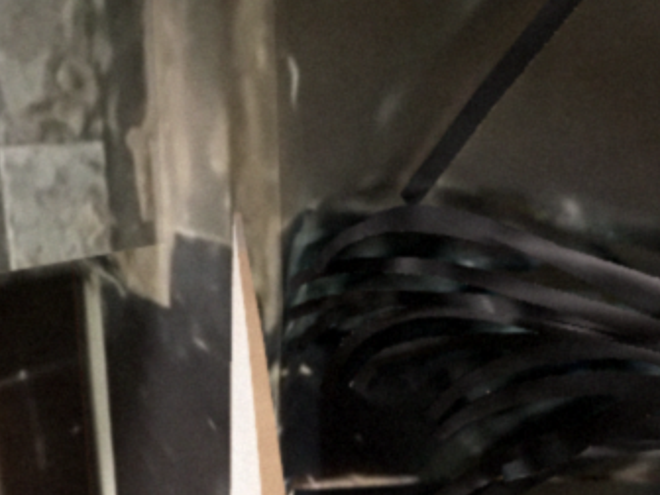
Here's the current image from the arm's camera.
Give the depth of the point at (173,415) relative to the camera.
39.4 centimetres
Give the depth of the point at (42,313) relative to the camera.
43.5 centimetres
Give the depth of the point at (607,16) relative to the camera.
22.5 centimetres
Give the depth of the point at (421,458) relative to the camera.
29.8 centimetres
